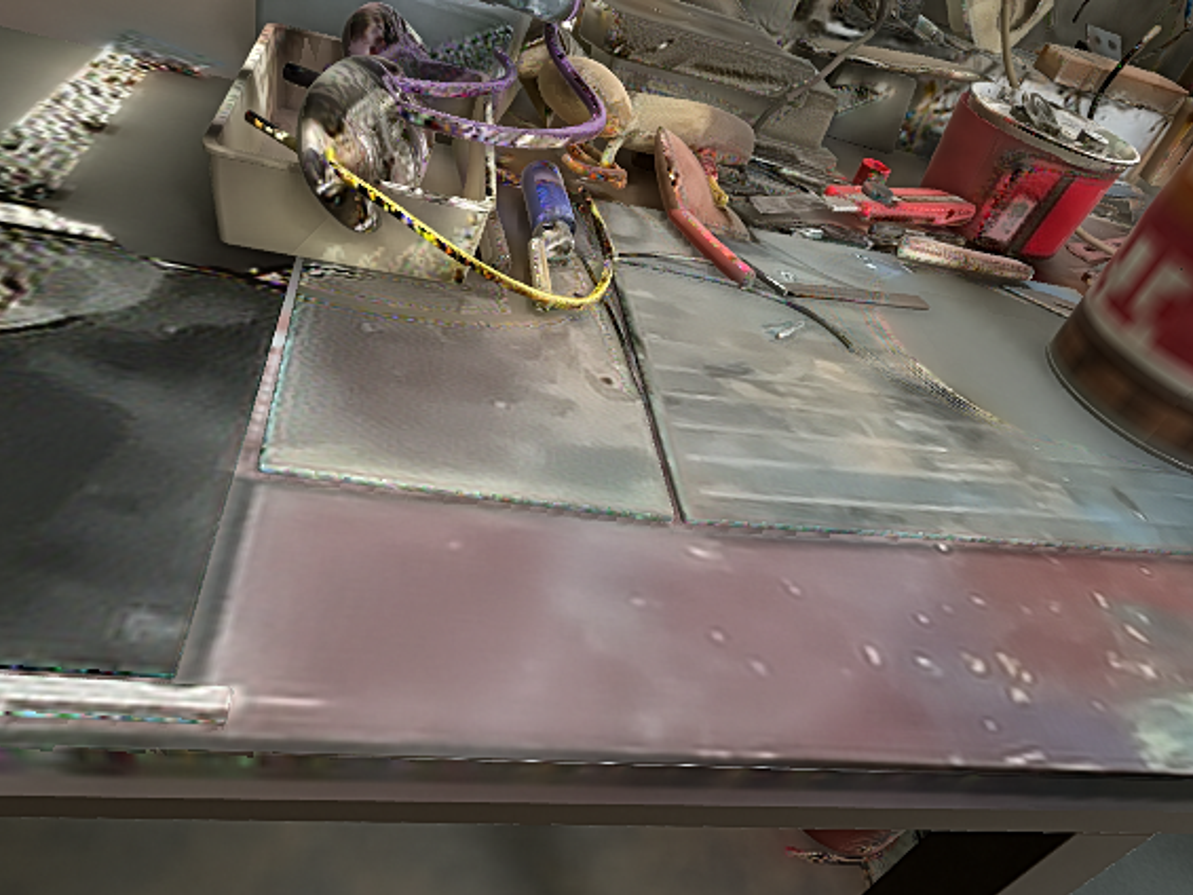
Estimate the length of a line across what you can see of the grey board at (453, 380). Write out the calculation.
Actual span ≈ 14.8 cm
Opposite edges: (281, 360), (643, 404)
Span in the image = sqrt((643 - 281)^2 + (404 - 360)^2) = 365 px
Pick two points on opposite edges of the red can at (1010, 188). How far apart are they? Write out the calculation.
Actual span ≈ 12.2 cm
Opposite edges: (935, 148), (1078, 225)
Span in the image = sqrt((1078 - 935)^2 + (225 - 148)^2) = 162 px
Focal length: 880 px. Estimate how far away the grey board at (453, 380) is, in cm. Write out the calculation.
Depth = focal length * actual span / span in the image = 880 * 14.8 / 365 = 35.7 cm
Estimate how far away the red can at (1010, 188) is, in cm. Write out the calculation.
Depth = focal length * actual span / span in the image = 880 * 12.2 / 162 = 66.3 cm
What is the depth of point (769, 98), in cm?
64.8
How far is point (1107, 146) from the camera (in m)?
0.69
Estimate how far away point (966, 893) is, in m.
0.48
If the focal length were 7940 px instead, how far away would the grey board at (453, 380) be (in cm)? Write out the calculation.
Depth = focal length * actual span / span in the image = 7940 * 14.8 / 365 = 322.0 cm
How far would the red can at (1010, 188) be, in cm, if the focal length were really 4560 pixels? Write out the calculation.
Depth = focal length * actual span / span in the image = 4560 * 12.2 / 162 = 343.4 cm
